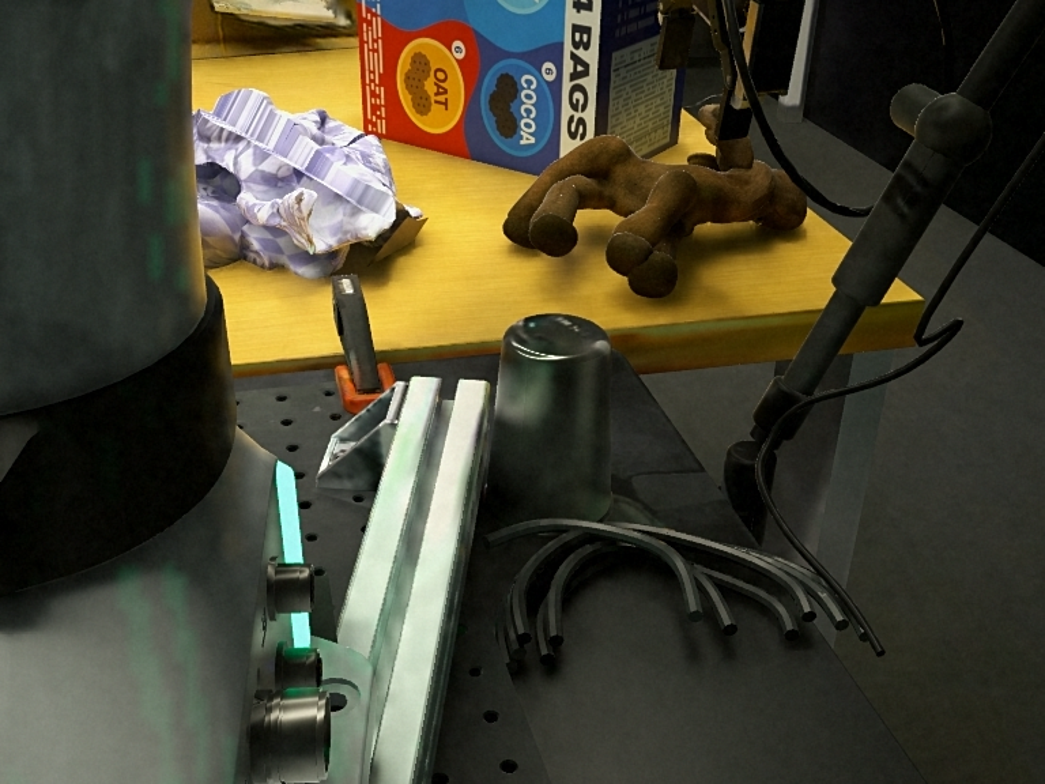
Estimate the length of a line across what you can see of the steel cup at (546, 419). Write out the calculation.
Actual size ≈ 5.4 cm
Edges: (494, 420), (610, 419)
Size in pixels = √((610 − 494)² + (420 − 419)²) = 116 px
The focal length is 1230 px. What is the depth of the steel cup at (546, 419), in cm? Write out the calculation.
Depth = focal length × actual size / size in pixels = 1230 × 5.4 / 116 = 57.3 cm
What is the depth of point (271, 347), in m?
0.747
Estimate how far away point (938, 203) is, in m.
0.564
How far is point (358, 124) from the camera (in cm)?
113.3
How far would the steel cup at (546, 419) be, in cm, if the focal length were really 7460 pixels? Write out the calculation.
Depth = focal length × actual size / size in pixels = 7460 × 5.4 / 116 = 347.3 cm
